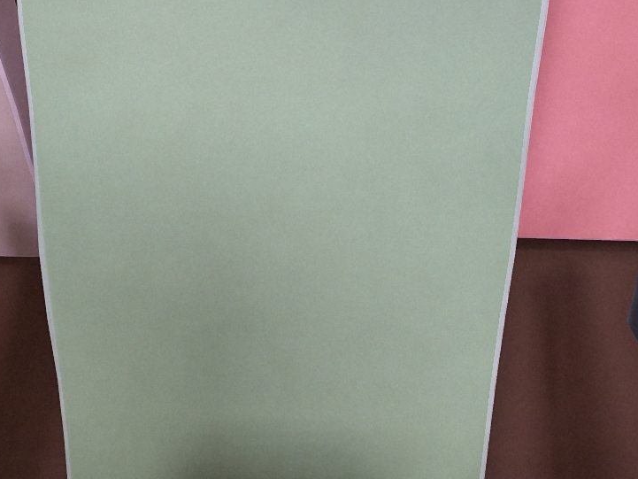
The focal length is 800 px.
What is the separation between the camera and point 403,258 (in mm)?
84

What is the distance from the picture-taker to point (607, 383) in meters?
0.108

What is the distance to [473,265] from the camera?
85mm

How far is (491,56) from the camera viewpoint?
0.251 feet

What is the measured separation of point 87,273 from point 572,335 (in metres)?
0.065

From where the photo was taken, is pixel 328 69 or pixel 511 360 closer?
pixel 328 69

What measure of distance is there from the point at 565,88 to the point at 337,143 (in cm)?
3.1

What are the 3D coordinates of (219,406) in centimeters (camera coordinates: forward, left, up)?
(9.1, 1.1, -1.9)

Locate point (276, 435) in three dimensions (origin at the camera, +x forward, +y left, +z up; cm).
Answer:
(9.3, 0.5, -2.3)

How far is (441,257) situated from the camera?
8.4 cm

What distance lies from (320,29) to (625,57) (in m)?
0.037

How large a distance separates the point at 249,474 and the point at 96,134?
44mm

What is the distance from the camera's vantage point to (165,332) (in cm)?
8.7

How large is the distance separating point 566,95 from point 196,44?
0.146ft

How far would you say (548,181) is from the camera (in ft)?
0.335

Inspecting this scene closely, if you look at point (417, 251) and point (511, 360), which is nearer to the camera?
point (417, 251)

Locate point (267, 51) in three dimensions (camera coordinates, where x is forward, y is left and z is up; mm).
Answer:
(76, 5, 18)

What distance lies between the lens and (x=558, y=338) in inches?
4.32

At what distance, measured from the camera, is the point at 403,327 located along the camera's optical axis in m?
0.087
